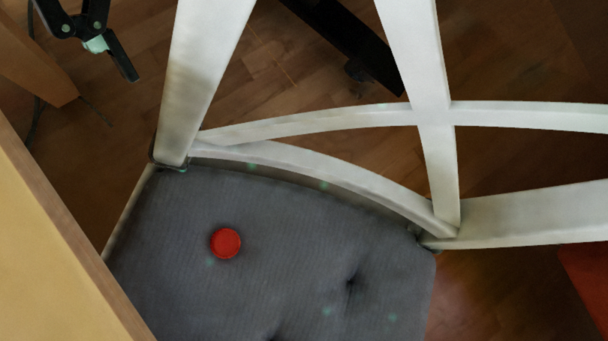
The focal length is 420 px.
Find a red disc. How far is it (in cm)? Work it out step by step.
Position in the image: (219, 240)
Endpoints: (210, 242), (240, 242)
Size in pixels = 240 - 210 = 30 px
Physical size ≈ 3.2 cm
Distance = focal length · physical size / size in pixels = 420 · 3.2 / 30 = 44.8 cm
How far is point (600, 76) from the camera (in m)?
1.171
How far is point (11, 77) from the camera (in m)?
0.606
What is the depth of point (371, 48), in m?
0.868
